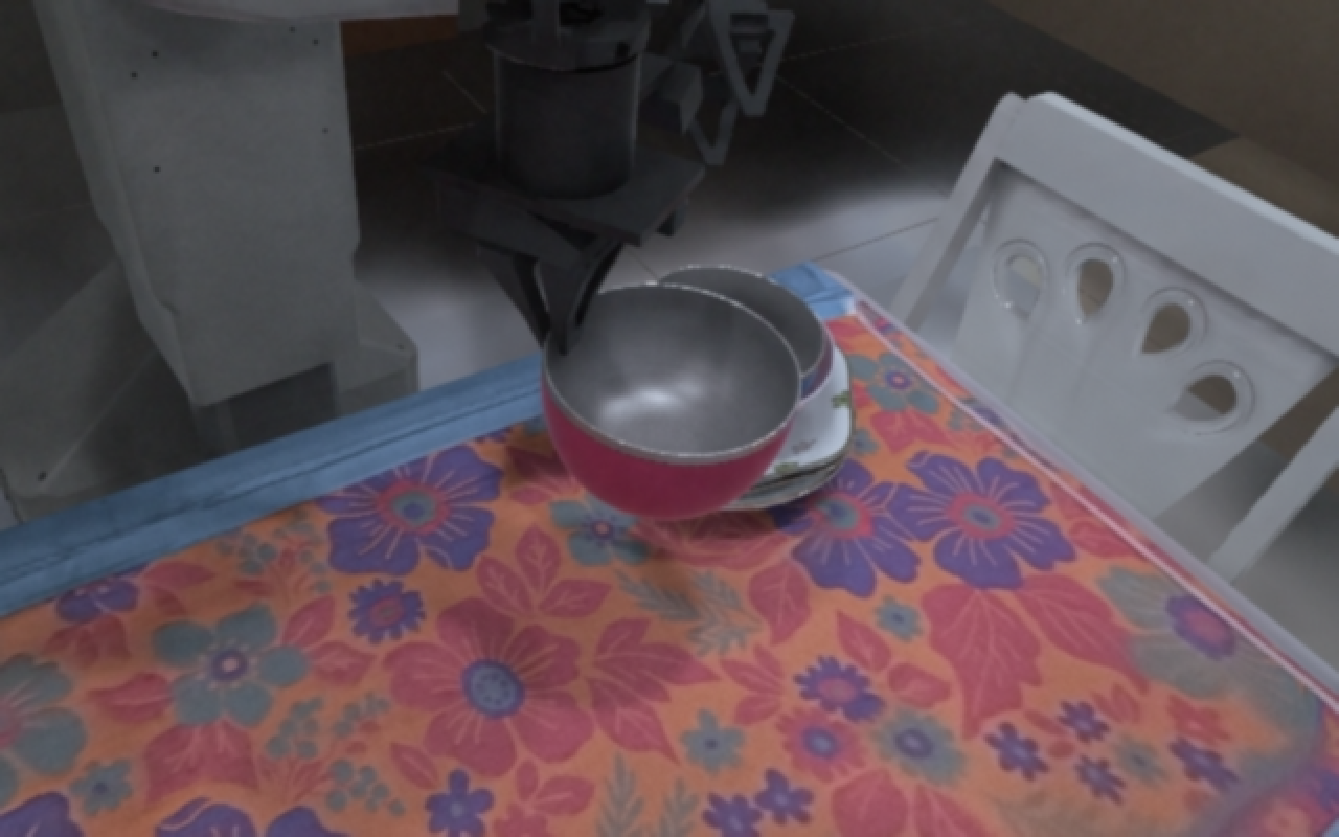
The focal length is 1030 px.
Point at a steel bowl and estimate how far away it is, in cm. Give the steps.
Position in the image: (724, 404)
Opposite edges: (542, 392), (796, 413)
Span in pixels = √((796 − 542)² + (413 − 392)²) = 255 px
True span ≈ 12.2 cm
Depth = focal length × true span ÷ span in pixels = 1030 × 12.2 ÷ 255 = 49.3 cm
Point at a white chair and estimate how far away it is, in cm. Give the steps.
Position in the image: (1262, 340)
Opposite edges: (939, 217), (1293, 405)
Span in pixels = √((1293 − 939)² + (405 − 217)²) = 401 px
True span ≈ 32.4 cm
Depth = focal length × true span ÷ span in pixels = 1030 × 32.4 ÷ 401 = 83.2 cm
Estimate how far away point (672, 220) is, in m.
0.449
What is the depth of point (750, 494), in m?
0.687
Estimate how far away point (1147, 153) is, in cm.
79.6
